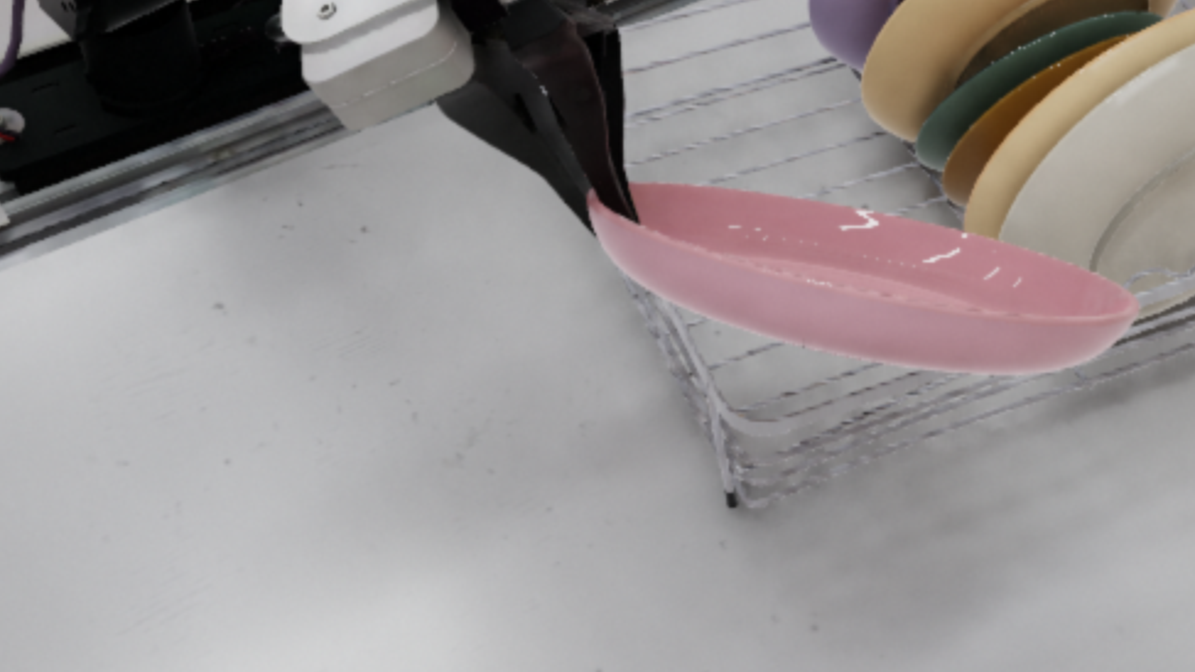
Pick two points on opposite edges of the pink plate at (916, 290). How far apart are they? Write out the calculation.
Actual size ≈ 17.3 cm
Edge pixels: (594, 231), (1121, 336)
Size in the image = √((1121 - 594)² + (336 - 231)²) = 537 px
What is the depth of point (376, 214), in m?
0.861
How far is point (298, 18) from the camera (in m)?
0.417
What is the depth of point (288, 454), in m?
0.752
